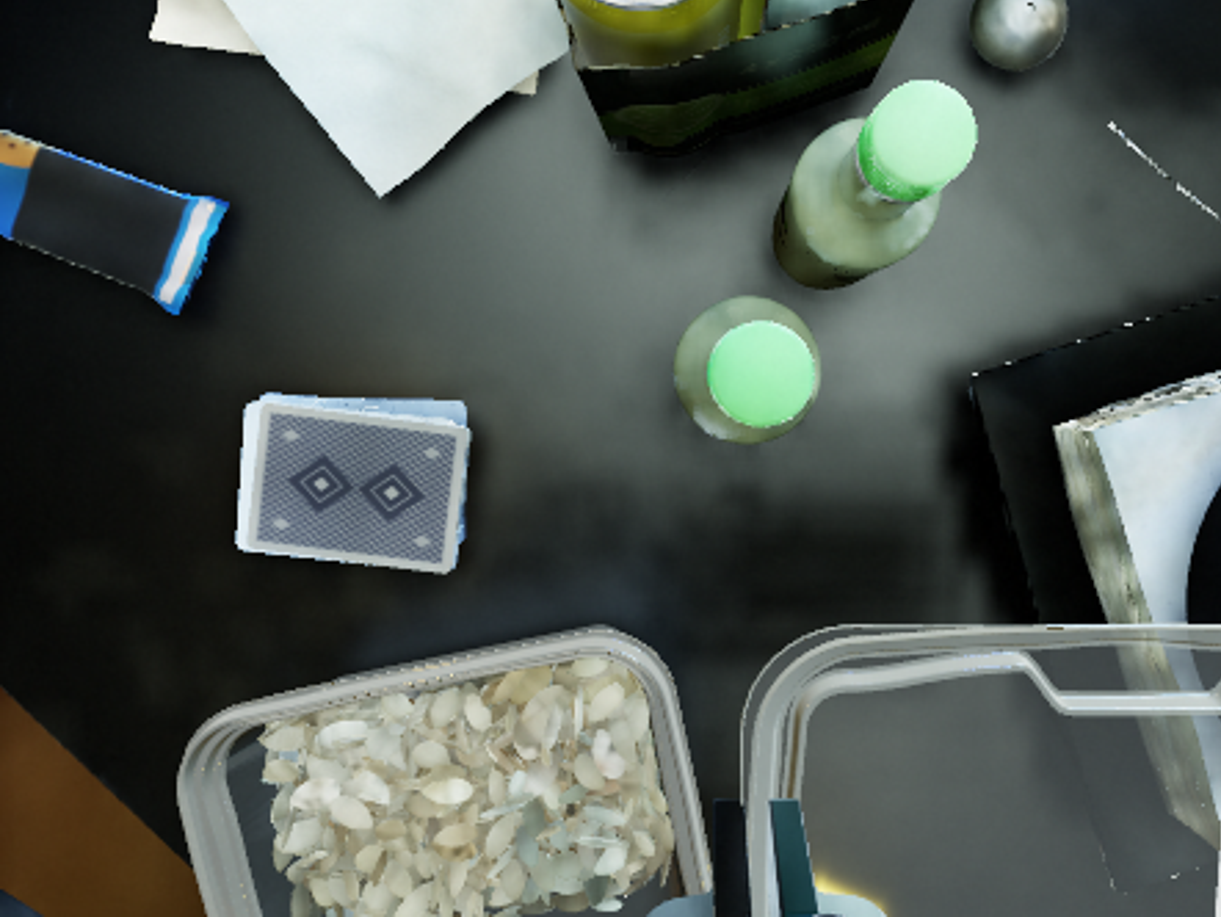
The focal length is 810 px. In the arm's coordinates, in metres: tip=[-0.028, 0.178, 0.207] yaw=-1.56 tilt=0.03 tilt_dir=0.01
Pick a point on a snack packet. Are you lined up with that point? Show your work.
Snack packet: pixel (45, 183)
Where the gripper would land: (730, 594)
Offset right in the picture: about -0.289 m
Offset up in the picture: about 0.178 m
Picture right, in the arm's axes = (cos(yaw), sin(yaw)) = (cos(-1.56), sin(-1.56)) = (0.011, -1.000)
Picture up, in the arm's axes = (-sin(yaw), cos(yaw)) = (1.000, 0.011)
Move = offset right * picture right + offset up * picture up = -0.289 * (0.011, -1.000) + 0.178 * (1.000, 0.011) = (0.175, 0.291) m
Target = tip + move = (-0.028, 0.178) + (0.175, 0.291) = (0.147, 0.469) m
Length of the move = sqrt(0.175^2 + 0.291^2) = 0.340 m
Lined up (within 0.02 m)? 0.340 >= 0.02, so no
